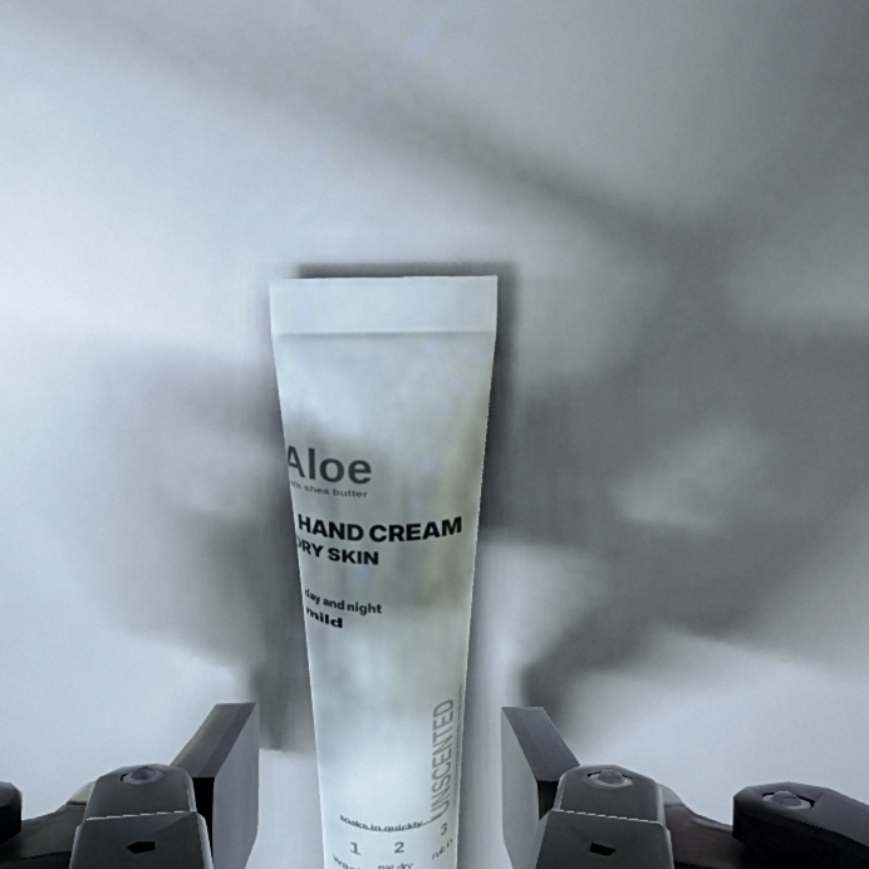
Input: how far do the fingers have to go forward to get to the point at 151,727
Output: Roughly 0.4 inches
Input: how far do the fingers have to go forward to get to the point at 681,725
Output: Roughly 0.4 inches
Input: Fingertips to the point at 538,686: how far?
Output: Roughly 1.2 inches
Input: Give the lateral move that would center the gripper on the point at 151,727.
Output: 1.6 inches to the left
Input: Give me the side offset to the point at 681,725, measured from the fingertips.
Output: 2.1 inches to the right
